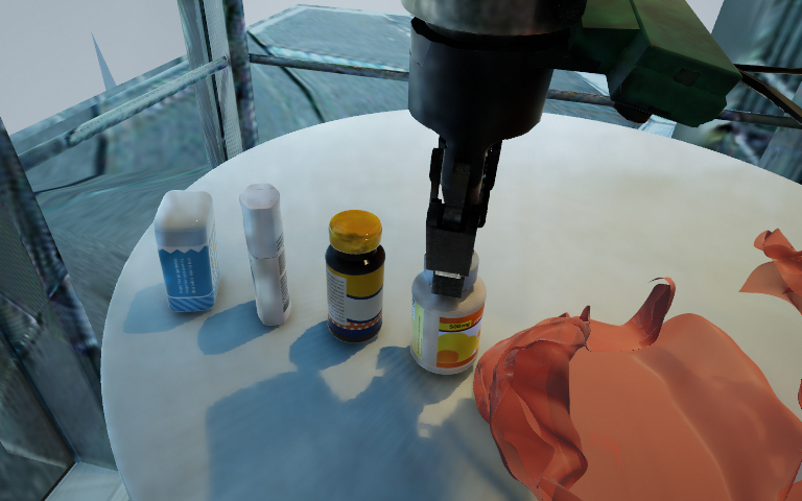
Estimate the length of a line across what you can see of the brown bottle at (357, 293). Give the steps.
True size ≈ 4.5 cm
Endpoints: (327, 293), (383, 293)
Apparent size = 383 - 327 = 56 px
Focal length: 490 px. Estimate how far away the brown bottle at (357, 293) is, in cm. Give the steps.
Depth = focal length · true size / apparent size = 490 · 4.5 / 56 = 39.4 cm
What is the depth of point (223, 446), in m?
0.333
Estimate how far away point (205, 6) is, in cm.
159.6
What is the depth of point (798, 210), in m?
0.655
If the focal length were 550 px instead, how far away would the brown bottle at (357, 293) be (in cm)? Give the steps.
Depth = focal length · true size / apparent size = 550 · 4.5 / 56 = 44.2 cm
